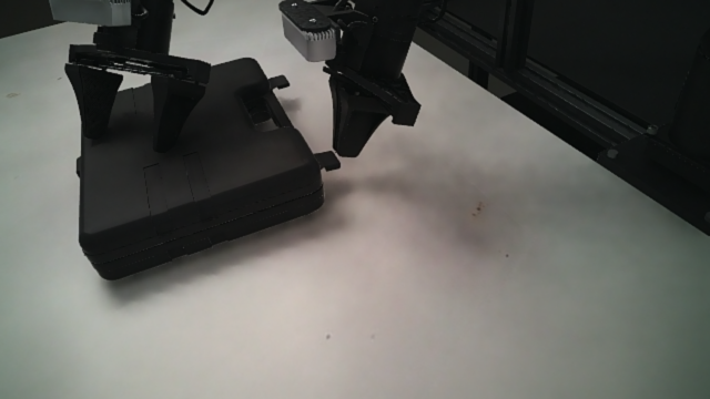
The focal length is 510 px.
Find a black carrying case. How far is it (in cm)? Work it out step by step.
Position in the image: (224, 185)
Endpoints: (80, 198), (292, 125)
Size in pixels = √((292 - 80)² + (198 - 125)²) = 224 px
Physical size ≈ 20.5 cm
Distance = focal length · physical size / size in pixels = 510 · 20.5 / 224 = 46.7 cm
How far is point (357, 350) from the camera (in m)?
0.38
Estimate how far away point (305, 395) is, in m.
0.36
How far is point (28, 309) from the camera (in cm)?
44.2
